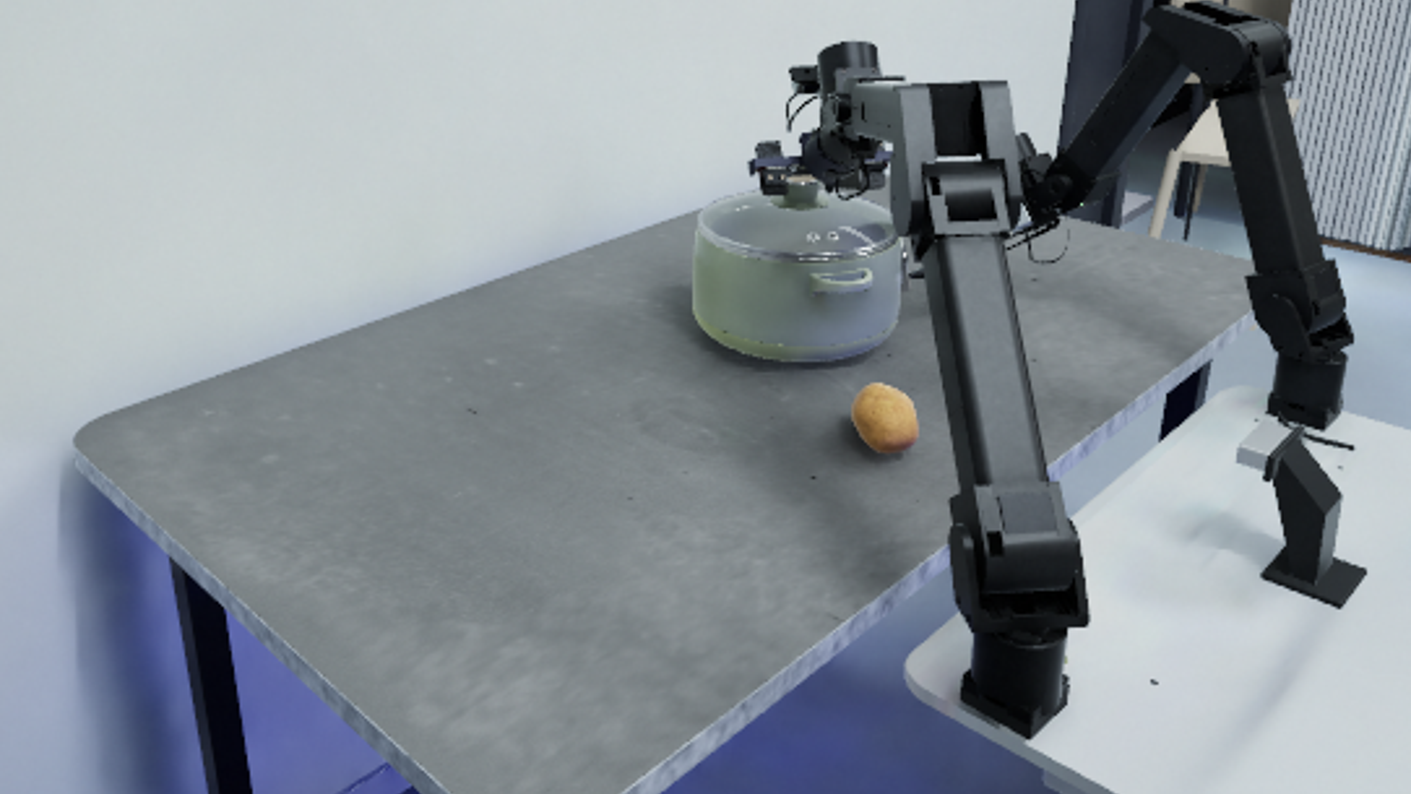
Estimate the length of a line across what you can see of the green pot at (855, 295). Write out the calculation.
Actual size ~ 23.9 cm
Edge pixels: (692, 289), (900, 303)
Size in the image = sqrt((900 - 692)**2 + (303 - 289)**2) = 208 px
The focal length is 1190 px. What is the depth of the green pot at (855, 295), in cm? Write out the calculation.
Depth = focal length * actual size / size in the image = 1190 * 23.9 / 208 = 136.7 cm
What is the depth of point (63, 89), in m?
1.182
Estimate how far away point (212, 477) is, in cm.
116.5
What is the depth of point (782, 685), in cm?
89.5
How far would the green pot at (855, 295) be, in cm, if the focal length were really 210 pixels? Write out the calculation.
Depth = focal length * actual size / size in the image = 210 * 23.9 / 208 = 24.1 cm
